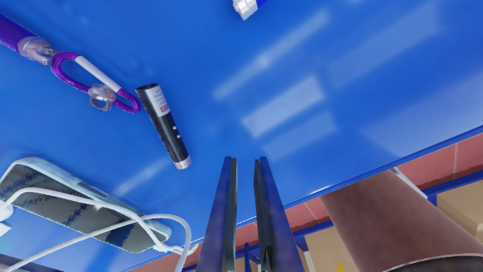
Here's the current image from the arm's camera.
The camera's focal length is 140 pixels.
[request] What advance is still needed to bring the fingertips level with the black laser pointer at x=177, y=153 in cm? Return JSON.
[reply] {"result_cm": 2.0}
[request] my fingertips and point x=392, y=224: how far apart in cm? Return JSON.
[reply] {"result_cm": 30.5}
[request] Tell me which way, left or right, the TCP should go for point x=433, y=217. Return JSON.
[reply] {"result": "right"}
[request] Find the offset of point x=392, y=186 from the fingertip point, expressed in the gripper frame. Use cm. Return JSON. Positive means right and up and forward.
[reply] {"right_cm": 28.5, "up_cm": -16.0, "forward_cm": 12.6}
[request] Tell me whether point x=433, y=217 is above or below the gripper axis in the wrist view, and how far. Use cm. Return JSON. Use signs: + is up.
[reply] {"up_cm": -16.0}
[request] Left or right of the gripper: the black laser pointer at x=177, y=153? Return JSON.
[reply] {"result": "left"}
